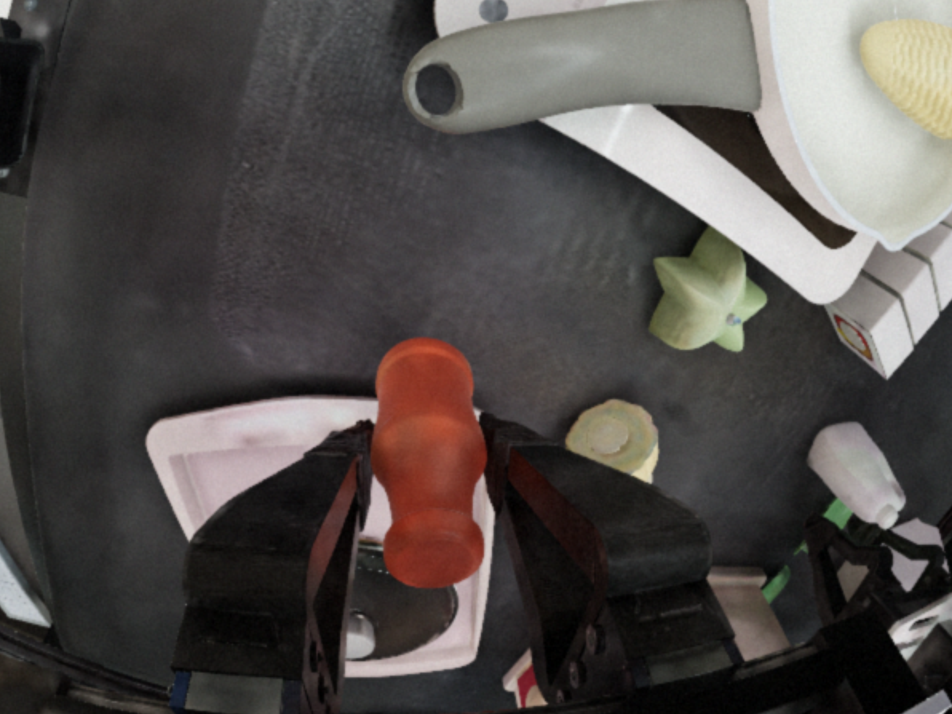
* **tool tip to the green toy star fruit along axis:** 2.6 centimetres
* **alignment offset from the gripper's centerline to the white bottle located at (852, 451):** Right 23.6 centimetres / down 5.8 centimetres
* **fingertip plane to the white bottle located at (852, 451):** 3.2 centimetres
* **lateral correction for the green toy star fruit:** Right
* **Up/down (gripper camera) from the gripper axis to the green toy star fruit:** Up
